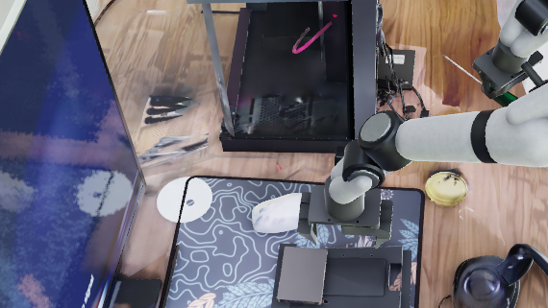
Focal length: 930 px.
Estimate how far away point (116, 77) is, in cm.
182.5
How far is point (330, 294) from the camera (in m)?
1.464
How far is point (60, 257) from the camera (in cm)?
128.2
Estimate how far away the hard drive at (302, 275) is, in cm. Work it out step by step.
Real size ≈ 6.9 cm
Edges: (280, 273), (323, 277)
Size in the image = sqrt((323 - 280)^2 + (277 - 273)^2) = 43 px
Distance = focal length * real size / size in the image = 930 * 6.9 / 43 = 149.2 cm
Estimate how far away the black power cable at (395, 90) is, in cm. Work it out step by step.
Real size ≈ 8.1 cm
Edges: (386, 75), (409, 113)
Size in the image = sqrt((409 - 386)^2 + (113 - 75)^2) = 44 px
Distance = focal length * real size / size in the image = 930 * 8.1 / 44 = 171.2 cm
